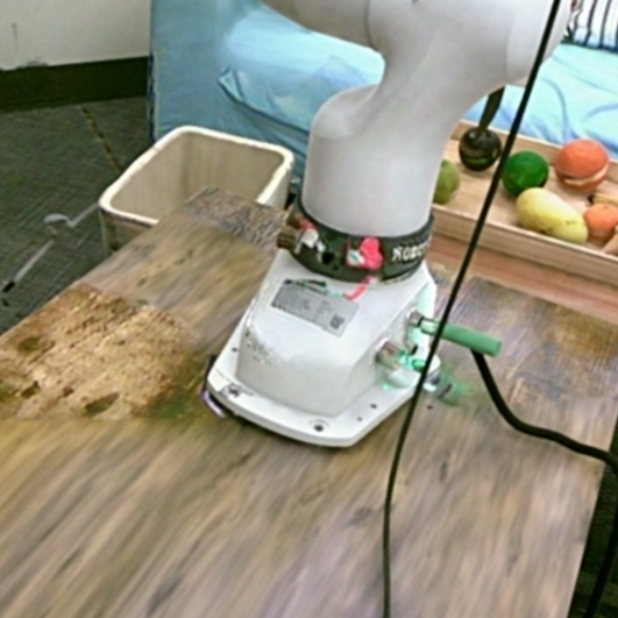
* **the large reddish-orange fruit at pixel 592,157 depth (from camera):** 1.4m
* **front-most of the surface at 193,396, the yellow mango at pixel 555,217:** The surface at 193,396
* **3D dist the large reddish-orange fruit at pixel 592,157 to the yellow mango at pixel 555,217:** 0.2m
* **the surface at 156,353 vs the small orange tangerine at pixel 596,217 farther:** The small orange tangerine at pixel 596,217
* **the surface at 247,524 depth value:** 0.8m
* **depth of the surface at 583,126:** 1.8m
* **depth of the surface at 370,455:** 0.8m
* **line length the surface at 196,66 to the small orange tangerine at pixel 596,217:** 0.9m
